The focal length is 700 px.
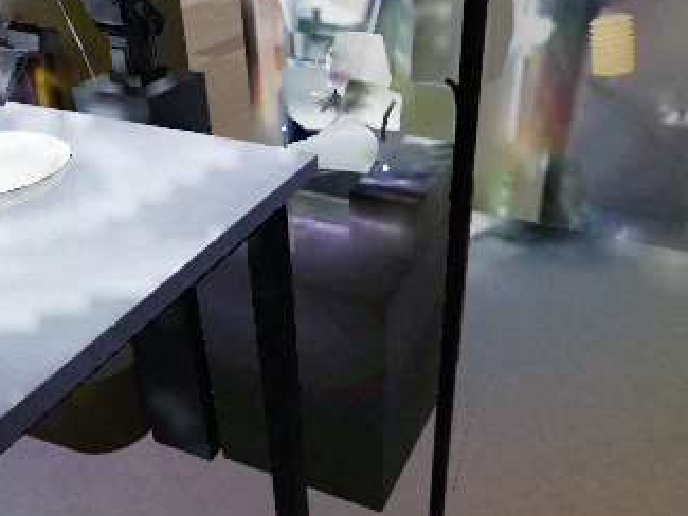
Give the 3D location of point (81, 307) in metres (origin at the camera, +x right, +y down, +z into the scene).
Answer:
(-0.210, 0.040, 0.571)

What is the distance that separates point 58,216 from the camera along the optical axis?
0.707 metres

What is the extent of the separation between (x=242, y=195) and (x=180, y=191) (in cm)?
6.7

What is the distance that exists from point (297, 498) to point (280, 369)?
266 mm

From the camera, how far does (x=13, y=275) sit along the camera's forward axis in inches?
24.18

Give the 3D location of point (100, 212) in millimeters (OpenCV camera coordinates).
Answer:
(-243, -45, 714)

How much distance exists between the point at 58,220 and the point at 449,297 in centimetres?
41.7

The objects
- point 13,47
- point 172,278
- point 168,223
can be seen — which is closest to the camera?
point 172,278

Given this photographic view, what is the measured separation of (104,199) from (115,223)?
57mm

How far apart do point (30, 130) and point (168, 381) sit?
1.917ft

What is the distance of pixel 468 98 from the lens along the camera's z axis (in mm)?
664

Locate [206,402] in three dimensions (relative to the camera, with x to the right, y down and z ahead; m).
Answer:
(-0.263, 0.278, 1.343)

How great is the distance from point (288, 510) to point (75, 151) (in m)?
0.629

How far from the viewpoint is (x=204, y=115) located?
3.776 ft

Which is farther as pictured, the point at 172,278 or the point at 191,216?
the point at 191,216

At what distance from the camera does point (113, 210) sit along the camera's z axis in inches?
28.23

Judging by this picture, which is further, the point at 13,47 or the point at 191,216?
the point at 13,47

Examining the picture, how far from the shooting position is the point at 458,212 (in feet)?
2.388

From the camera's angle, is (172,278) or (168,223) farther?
(168,223)

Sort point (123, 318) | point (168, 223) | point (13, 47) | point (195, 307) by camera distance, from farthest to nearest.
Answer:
point (195, 307)
point (13, 47)
point (168, 223)
point (123, 318)

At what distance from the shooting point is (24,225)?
0.693 metres

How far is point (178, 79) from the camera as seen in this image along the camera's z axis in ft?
3.606

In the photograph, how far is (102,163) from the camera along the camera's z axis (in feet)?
2.683
